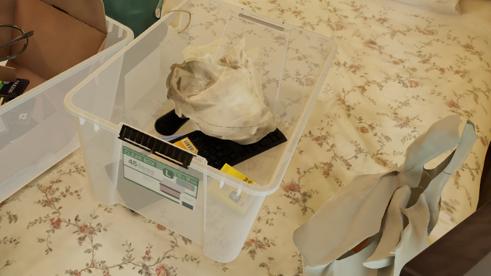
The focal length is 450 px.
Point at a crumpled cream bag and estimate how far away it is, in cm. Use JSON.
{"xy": [237, 87], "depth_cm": 96.9}
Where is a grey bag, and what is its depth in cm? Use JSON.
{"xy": [376, 245], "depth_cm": 69.0}
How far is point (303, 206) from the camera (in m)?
0.951
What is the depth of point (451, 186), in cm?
102.0
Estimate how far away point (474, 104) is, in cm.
127.0
